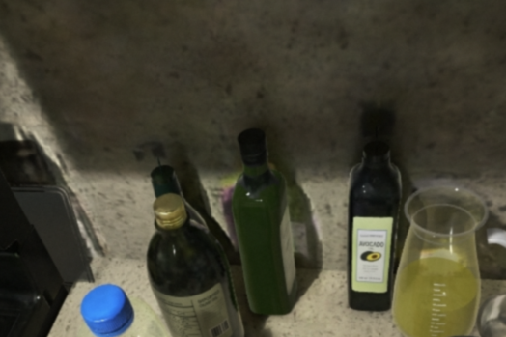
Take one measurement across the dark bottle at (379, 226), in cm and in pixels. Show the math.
Physical size: about 5.4 cm
Edges: (346, 225), (397, 227)
Size in pixels = sqrt((397 - 346)^2 + (227 - 225)^2) = 51 px
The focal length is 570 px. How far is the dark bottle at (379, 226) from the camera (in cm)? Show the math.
Distance from the camera = focal length * physical size / size in pixels = 570 * 5.4 / 51 = 60.4 cm
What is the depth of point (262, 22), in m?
0.565
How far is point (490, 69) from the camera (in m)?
0.539
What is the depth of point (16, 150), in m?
0.791
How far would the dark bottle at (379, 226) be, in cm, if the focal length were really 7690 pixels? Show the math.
Distance from the camera = focal length * physical size / size in pixels = 7690 * 5.4 / 51 = 814.2 cm
